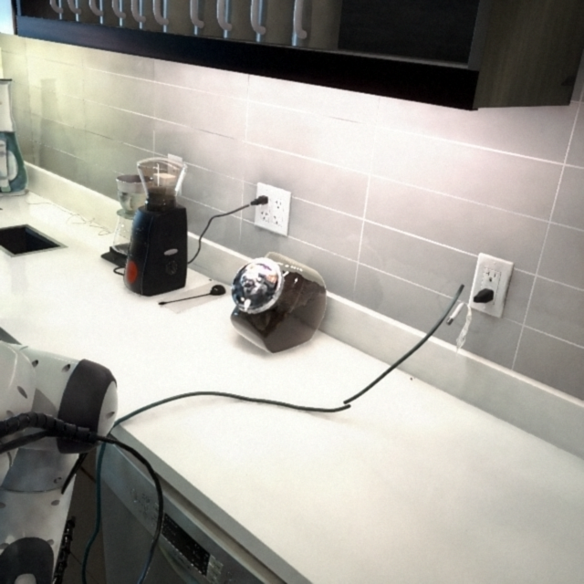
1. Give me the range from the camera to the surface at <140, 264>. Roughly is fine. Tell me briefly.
Estimated at 1.6 m.
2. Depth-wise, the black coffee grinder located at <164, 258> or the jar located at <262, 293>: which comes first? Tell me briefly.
Going with the jar.
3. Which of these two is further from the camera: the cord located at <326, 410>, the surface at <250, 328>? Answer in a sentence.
It's the surface at <250, 328>.
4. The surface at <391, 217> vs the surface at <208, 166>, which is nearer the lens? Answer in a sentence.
Pretty sure it's the surface at <391, 217>.
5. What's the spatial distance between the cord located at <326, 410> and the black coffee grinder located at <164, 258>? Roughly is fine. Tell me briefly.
About 0.7 m.
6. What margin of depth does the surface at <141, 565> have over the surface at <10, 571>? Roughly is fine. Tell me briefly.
By about 0.5 m.
